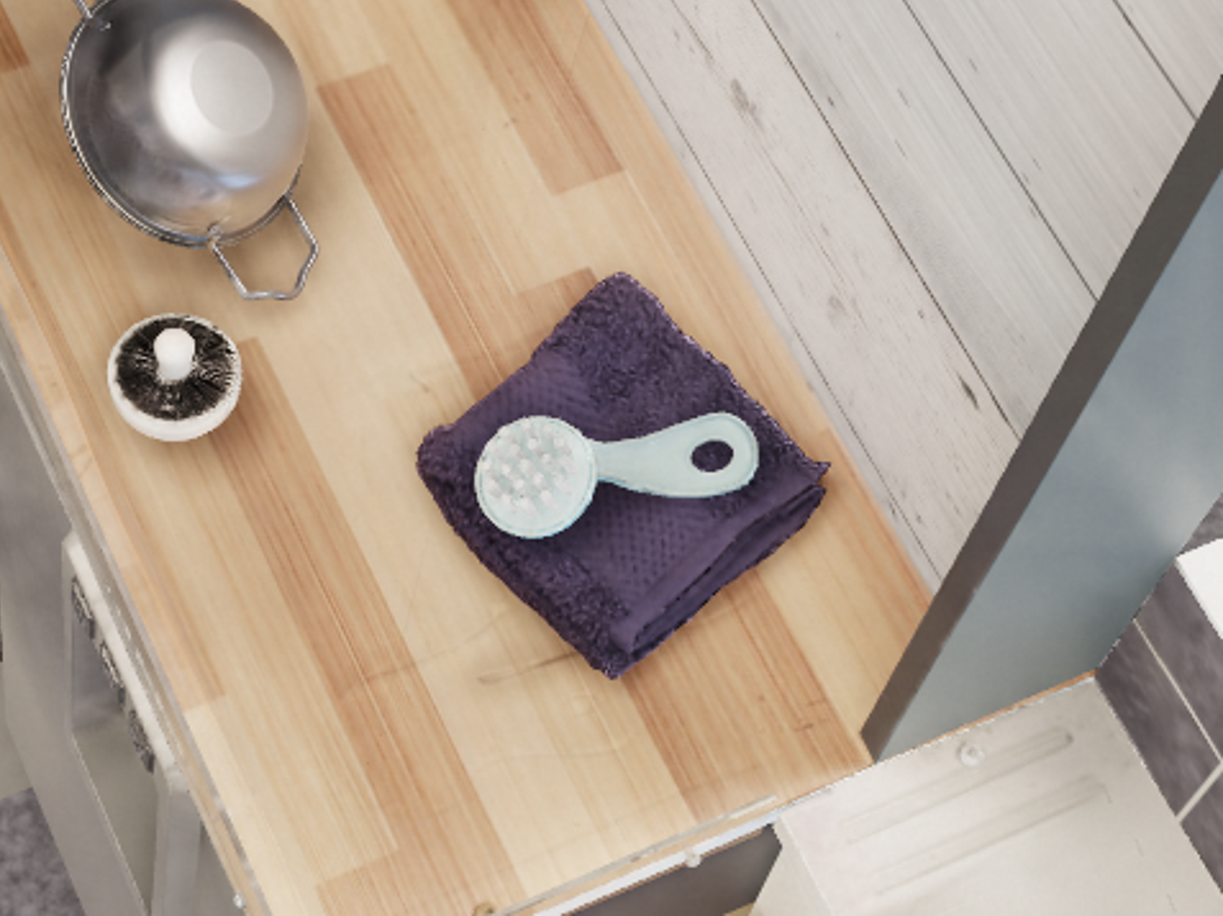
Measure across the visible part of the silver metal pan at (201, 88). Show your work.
Real size ≈ 8.8 cm
Opposite edges: (118, 215), (260, 15)
Size in pixels = √((260 − 118)² + (215 − 15)²) = 245 px
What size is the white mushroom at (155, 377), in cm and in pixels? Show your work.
Real size ≈ 4.4 cm
Opposite edges: (108, 377), (241, 377)
Size in pixels = 241 − 108 = 133 px
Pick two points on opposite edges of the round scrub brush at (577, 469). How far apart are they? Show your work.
Real size ≈ 9.8 cm
Opposite edges: (474, 487), (755, 440)
Size in pixels = √((755 − 474)² + (487 − 440)²) = 285 px
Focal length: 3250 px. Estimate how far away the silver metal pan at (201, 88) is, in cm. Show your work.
Distance = focal length × real size / size in pixels = 3250 × 8.8 / 245 = 116.7 cm
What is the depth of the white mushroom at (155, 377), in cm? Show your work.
Distance = focal length × real size / size in pixels = 3250 × 4.4 / 133 = 107.5 cm
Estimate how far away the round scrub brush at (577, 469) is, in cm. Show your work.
Distance = focal length × real size / size in pixels = 3250 × 9.8 / 285 = 111.8 cm
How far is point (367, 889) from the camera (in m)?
1.024
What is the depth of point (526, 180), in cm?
117.0
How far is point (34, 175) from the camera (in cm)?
115.3
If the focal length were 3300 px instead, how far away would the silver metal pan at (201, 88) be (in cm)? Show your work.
Distance = focal length × real size / size in pixels = 3300 × 8.8 / 245 = 118.5 cm
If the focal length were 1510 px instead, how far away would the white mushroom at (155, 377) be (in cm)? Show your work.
Distance = focal length × real size / size in pixels = 1510 × 4.4 / 133 = 50.0 cm
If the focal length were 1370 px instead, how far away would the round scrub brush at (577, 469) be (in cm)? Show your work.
Distance = focal length × real size / size in pixels = 1370 × 9.8 / 285 = 47.1 cm
